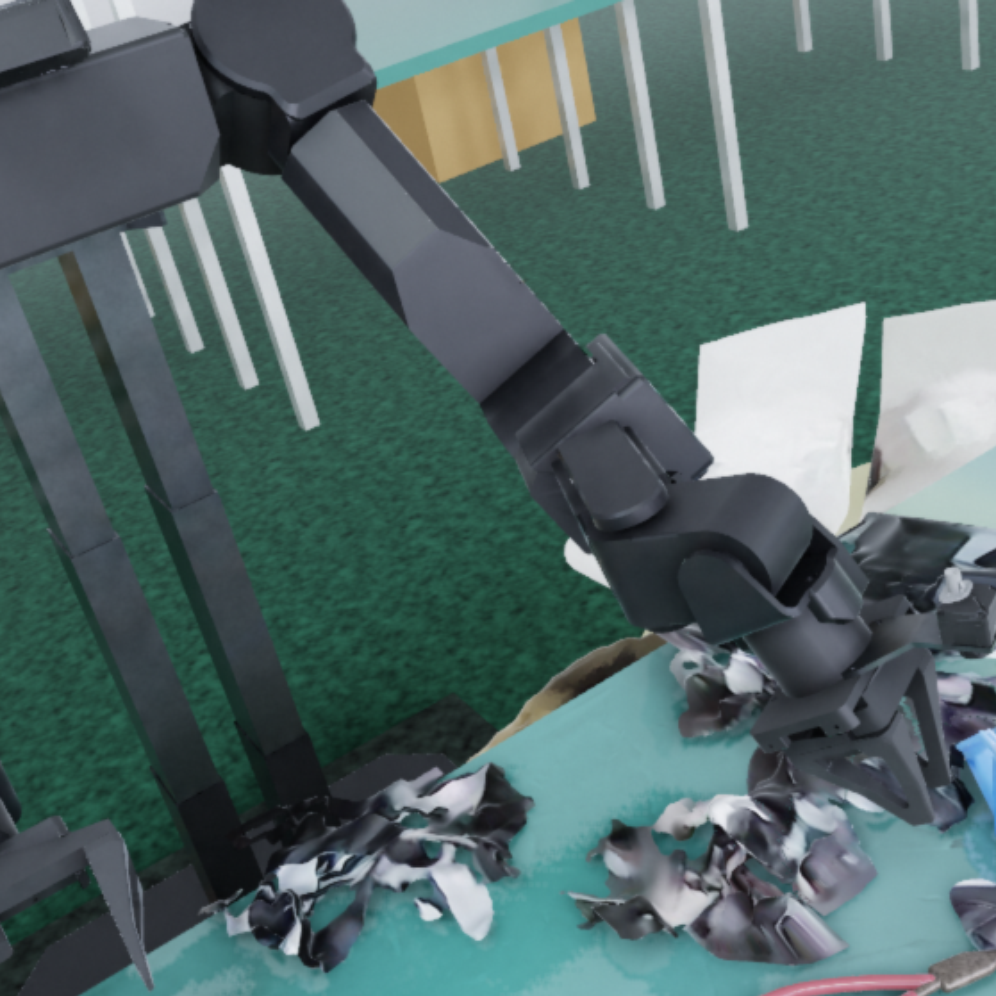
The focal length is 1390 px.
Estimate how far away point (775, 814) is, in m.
0.901
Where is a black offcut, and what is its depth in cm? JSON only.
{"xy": [315, 841], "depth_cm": 99.6}
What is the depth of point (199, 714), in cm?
248.2
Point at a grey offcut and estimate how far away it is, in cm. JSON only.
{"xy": [816, 873], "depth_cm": 87.1}
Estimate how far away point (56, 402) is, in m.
1.139
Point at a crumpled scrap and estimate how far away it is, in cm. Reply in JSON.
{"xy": [348, 864], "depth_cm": 96.9}
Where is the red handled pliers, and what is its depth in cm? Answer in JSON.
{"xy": [977, 964], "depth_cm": 79.3}
